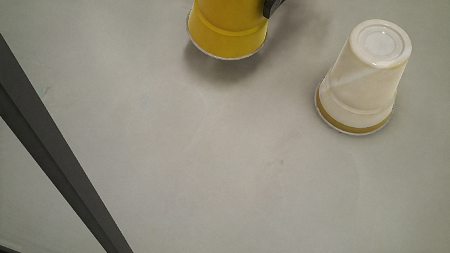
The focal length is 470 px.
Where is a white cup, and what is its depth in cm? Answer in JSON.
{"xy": [372, 69], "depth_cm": 34.9}
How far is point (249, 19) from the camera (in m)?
0.368
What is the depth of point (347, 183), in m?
0.386
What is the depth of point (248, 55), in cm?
40.1
